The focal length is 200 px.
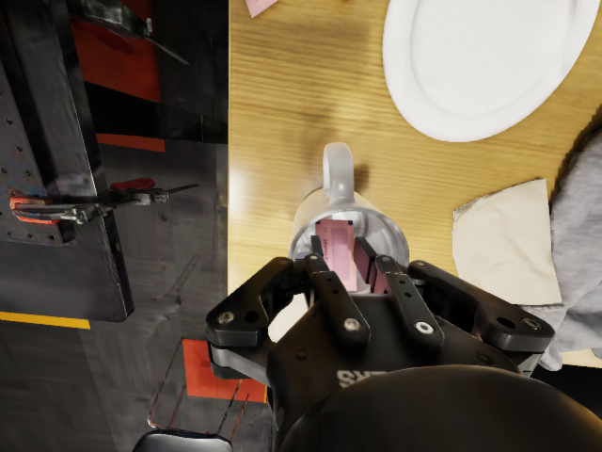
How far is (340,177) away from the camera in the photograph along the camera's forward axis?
0.442ft

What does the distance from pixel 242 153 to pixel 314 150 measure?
82 millimetres

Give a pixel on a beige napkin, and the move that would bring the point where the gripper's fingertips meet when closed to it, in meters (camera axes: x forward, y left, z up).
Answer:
(485, 247), offset (0.089, -0.209, -0.011)

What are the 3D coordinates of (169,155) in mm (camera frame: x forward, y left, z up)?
(979, 638, 341)

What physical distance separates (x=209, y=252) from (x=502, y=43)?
125.2cm

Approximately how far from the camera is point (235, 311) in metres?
0.080

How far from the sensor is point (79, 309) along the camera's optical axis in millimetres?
303

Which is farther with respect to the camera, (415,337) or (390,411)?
(415,337)

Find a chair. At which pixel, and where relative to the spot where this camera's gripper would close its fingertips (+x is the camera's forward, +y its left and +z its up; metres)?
(172, 441), offset (0.912, 0.720, -1.139)

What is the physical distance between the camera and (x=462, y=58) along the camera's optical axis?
186mm

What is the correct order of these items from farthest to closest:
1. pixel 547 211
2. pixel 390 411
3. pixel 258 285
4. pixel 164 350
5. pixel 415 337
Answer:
pixel 164 350, pixel 547 211, pixel 258 285, pixel 415 337, pixel 390 411

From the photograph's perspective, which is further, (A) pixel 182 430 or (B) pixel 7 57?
(A) pixel 182 430

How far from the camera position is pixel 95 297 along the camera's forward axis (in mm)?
295

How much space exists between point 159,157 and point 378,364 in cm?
122.4

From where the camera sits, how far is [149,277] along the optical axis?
122.1cm

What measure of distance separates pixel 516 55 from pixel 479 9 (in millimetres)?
54

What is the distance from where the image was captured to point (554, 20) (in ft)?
0.578

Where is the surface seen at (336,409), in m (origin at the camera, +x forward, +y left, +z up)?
(0.038, -0.007, -0.034)

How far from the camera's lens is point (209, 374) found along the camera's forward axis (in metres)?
1.514
